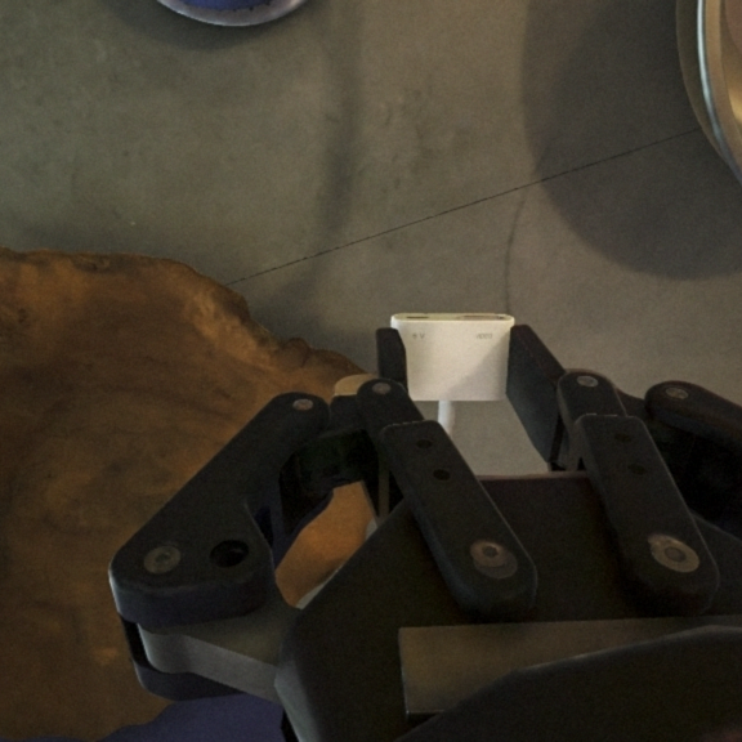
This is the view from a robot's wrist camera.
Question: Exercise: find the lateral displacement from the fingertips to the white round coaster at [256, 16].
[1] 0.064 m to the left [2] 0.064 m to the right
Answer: 1

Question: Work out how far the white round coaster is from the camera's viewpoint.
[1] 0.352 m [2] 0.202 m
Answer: 2

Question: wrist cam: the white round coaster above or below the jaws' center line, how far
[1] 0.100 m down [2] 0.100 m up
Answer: 2

